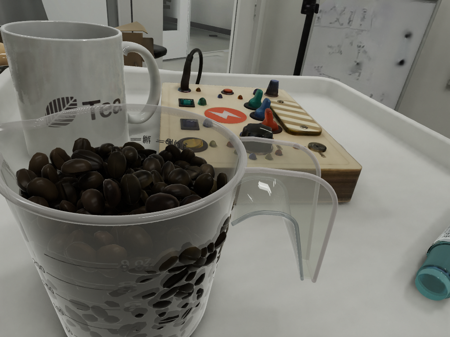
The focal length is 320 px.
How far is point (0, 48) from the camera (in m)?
0.377
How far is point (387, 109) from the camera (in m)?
0.391
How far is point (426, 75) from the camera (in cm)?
158.7
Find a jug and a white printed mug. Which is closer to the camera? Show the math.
Jug: pixel (84, 267), depth ≈ 8.9 cm
White printed mug: pixel (78, 50), depth ≈ 20.9 cm
Depths: 8.9 < 20.9
Closer to the camera: jug
